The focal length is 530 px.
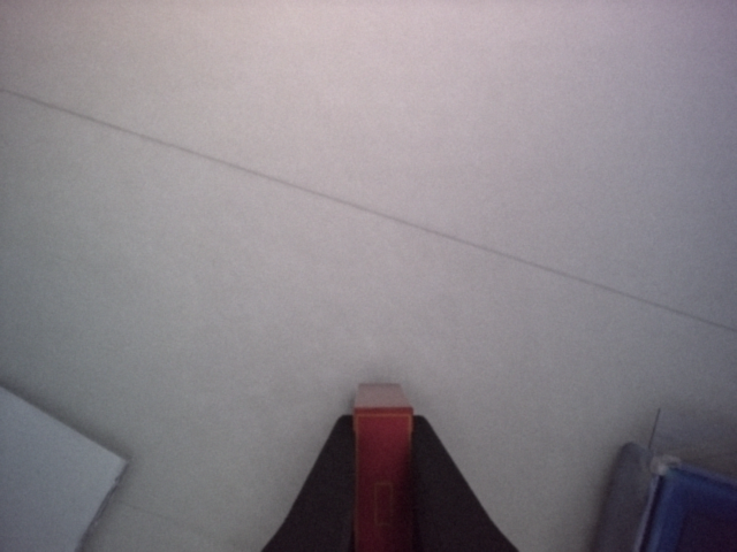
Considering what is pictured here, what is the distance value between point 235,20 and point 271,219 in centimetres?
5.4

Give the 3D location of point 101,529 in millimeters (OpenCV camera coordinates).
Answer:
(-68, 64, 135)

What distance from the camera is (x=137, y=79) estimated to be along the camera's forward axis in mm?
141

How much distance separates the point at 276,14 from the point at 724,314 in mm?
141

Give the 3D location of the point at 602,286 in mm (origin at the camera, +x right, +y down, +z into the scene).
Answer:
(60, 3, 137)

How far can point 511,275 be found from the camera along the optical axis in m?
0.137

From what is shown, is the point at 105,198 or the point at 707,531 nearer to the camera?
the point at 707,531

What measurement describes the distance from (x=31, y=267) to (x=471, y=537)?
0.130 metres

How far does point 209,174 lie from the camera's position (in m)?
0.139

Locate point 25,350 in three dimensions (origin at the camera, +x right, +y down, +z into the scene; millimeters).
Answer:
(-88, 19, 137)

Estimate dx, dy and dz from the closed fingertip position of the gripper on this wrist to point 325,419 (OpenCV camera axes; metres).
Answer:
(-0.014, 0.005, 0.034)

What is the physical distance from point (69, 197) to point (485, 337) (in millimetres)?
114

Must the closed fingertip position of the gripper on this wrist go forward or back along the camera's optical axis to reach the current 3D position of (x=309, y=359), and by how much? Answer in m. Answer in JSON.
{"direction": "forward", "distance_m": 0.035}

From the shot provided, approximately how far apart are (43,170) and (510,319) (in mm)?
128

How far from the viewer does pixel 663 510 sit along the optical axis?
0.116m

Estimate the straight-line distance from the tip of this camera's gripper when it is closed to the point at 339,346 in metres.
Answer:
0.039

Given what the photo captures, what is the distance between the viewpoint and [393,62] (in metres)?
0.141

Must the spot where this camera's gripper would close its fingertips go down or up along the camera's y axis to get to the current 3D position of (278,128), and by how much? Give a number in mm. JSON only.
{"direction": "up", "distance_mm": 70}

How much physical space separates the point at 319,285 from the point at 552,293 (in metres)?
0.060

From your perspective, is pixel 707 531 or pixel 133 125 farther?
pixel 133 125

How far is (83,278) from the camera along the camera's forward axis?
0.453ft

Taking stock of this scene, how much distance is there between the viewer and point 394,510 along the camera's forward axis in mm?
89

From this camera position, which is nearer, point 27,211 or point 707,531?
point 707,531

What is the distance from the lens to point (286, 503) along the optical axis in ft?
0.442

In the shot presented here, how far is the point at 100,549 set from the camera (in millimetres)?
134
